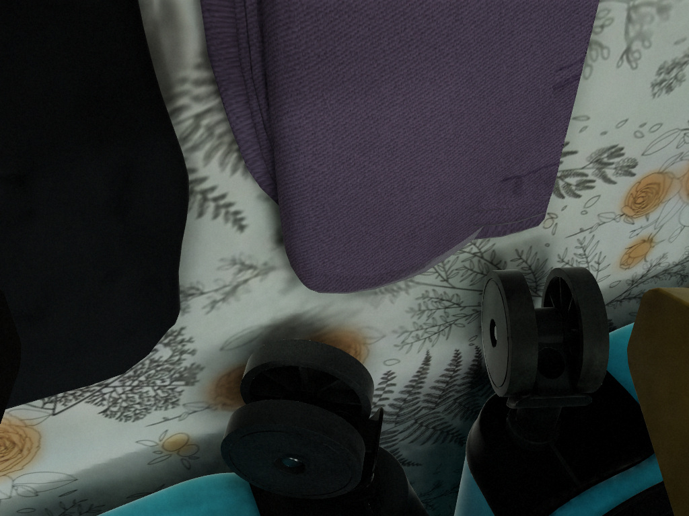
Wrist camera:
point [688, 13] camera depth: 10.7 inches
range offset point [346, 483] behind point [315, 41]: 2.8 inches
camera-to-point [602, 239] distance: 13.4 inches
deeper object, point [126, 2] vs point [410, 349]: point [410, 349]
